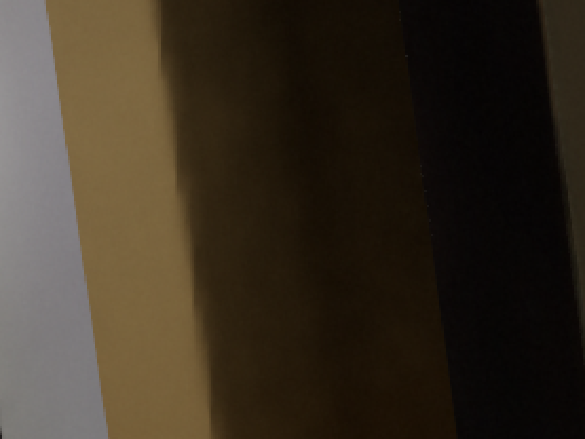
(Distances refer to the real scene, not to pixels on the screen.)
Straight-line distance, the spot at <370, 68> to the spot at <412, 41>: 6.3 inches.
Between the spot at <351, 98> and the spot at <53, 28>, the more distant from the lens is the spot at <351, 98>.
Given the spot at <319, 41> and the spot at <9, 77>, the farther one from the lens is the spot at <319, 41>.
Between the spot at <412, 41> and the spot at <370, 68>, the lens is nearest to the spot at <412, 41>.
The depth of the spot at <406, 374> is 14.8 inches.
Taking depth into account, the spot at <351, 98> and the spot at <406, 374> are 3.9 inches apart.
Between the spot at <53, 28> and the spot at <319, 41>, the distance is 3.7 inches.
